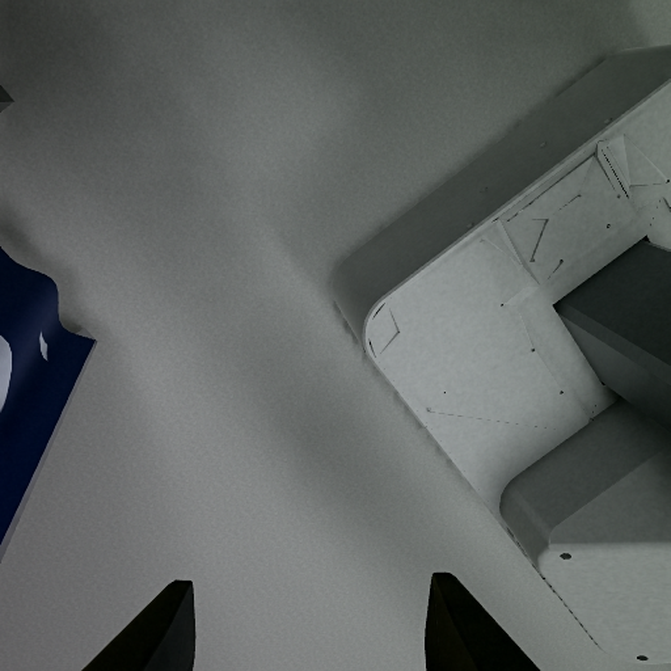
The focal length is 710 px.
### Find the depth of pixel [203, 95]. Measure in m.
~0.847 m

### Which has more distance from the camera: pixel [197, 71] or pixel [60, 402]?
pixel [197, 71]

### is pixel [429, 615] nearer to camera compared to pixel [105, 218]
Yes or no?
yes

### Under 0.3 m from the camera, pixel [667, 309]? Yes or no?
no

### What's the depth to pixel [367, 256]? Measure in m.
~0.843 m

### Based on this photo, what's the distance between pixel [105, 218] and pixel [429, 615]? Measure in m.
~0.845 m

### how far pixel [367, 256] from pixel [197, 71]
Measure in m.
~0.298 m

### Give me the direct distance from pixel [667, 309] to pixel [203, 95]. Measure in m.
~0.570 m

